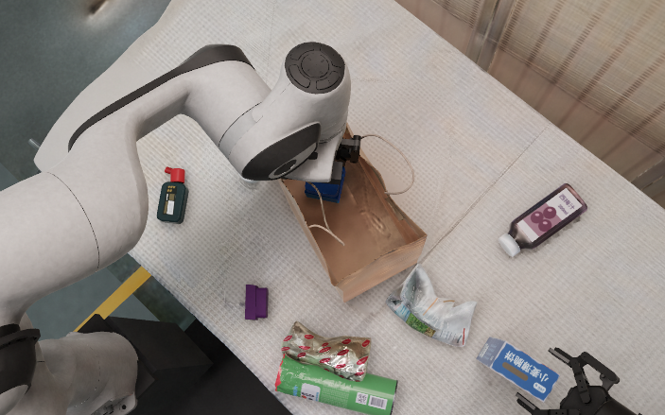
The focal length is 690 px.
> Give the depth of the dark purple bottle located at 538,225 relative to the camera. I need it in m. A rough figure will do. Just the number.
1.2
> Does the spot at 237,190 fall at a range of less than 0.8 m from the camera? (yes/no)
No
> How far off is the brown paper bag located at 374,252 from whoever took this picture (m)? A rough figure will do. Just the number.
1.3
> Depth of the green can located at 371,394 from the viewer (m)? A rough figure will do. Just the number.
1.2
